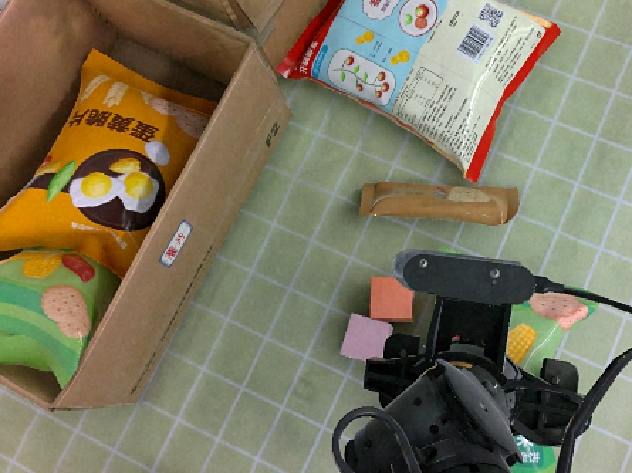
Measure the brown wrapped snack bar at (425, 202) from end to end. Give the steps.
Physical span: about 13.8 cm
Endpoints: (361, 199), (519, 207)
Span in the image = sqrt((519 - 361)^2 + (207 - 199)^2) = 158 px
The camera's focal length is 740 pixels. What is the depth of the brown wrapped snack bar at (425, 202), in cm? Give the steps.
Distance from the camera = focal length * physical span / span in the image = 740 * 13.8 / 158 = 64.6 cm
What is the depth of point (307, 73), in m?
0.69
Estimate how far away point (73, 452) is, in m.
0.65
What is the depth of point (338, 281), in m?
0.67
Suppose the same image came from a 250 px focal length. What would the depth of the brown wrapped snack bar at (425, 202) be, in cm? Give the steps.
Distance from the camera = focal length * physical span / span in the image = 250 * 13.8 / 158 = 21.8 cm
